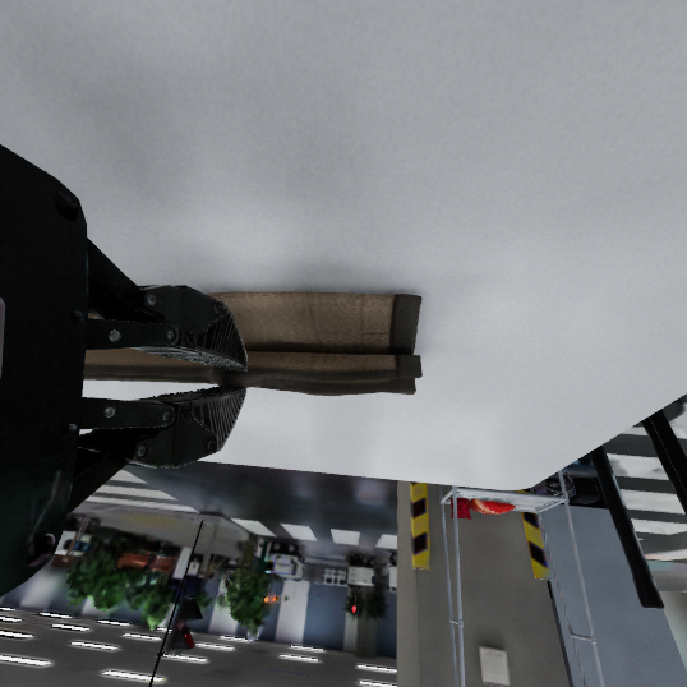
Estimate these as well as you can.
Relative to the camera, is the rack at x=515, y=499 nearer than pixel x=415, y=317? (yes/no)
no
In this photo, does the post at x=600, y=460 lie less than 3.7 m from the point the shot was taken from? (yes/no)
yes
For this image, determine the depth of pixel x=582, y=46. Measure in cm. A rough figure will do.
12 cm or so.
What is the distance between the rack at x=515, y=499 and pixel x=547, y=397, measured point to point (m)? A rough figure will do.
My estimate is 1.73 m.
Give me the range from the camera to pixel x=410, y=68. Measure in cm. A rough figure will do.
That's 13 cm.
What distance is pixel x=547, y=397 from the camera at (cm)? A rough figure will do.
29 cm or so.
